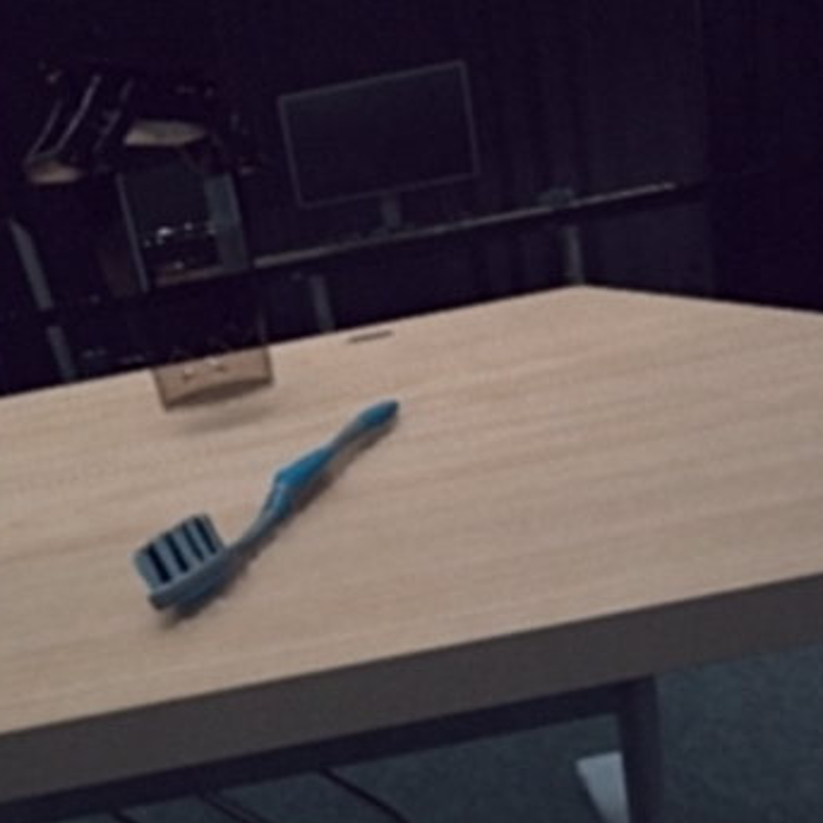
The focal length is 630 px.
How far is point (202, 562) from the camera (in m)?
0.174
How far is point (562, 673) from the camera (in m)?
0.138
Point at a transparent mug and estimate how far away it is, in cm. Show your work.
Location: (178, 337)
Edges: (180, 228), (216, 407)
Size in the image = √((216 - 180)² + (407 - 228)²) = 183 px
Real size ≈ 9.9 cm
Distance from the camera = focal length × real size / size in the image = 630 × 9.9 / 183 = 34.1 cm
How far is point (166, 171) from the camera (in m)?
2.045
